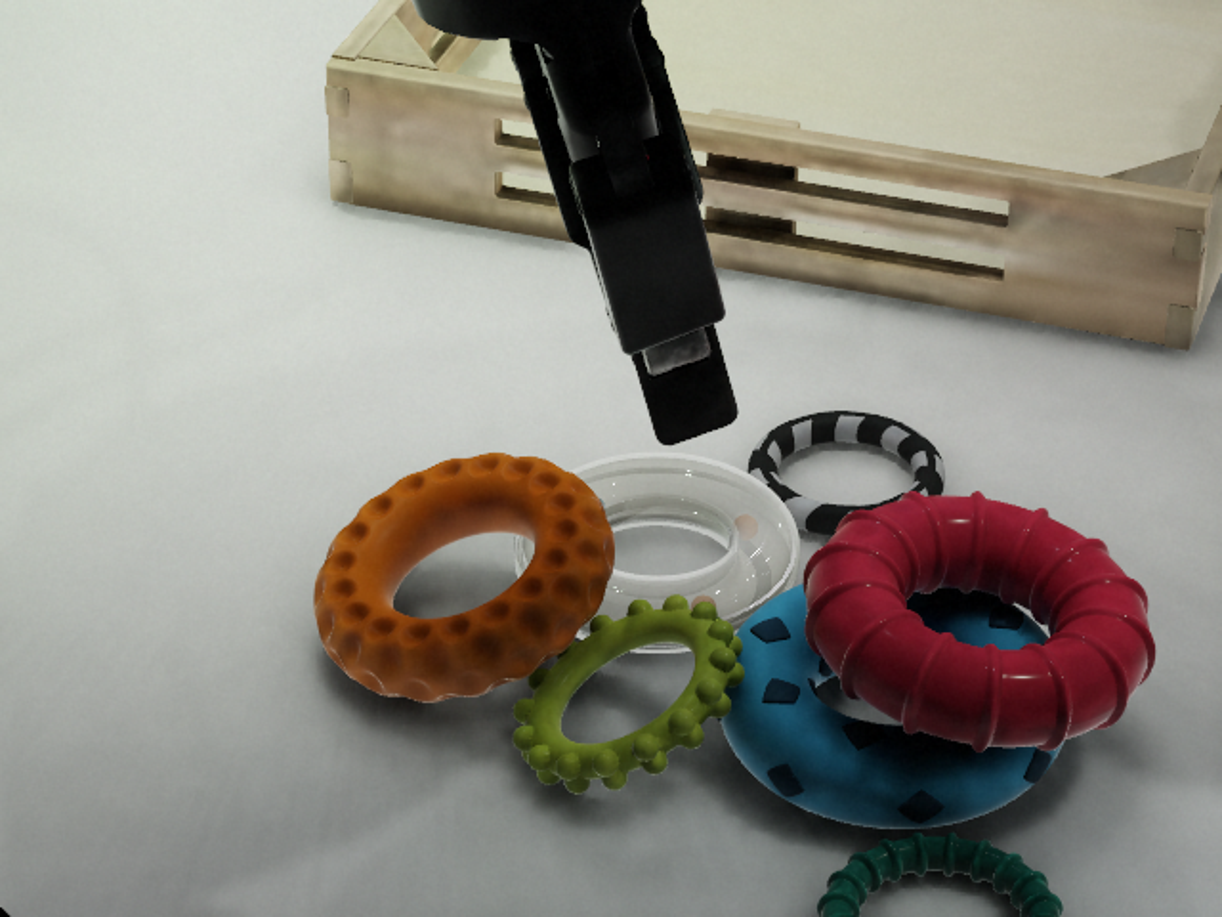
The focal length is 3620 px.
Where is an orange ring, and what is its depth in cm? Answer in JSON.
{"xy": [380, 562], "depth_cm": 103.6}
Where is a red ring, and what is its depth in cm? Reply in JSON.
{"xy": [1032, 577], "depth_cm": 99.3}
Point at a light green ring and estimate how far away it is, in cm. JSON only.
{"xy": [674, 629], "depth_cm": 100.0}
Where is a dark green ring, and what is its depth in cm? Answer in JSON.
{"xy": [1009, 879], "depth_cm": 94.4}
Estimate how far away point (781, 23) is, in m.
1.35
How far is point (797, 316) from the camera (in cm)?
118.9
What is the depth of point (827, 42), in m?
1.34
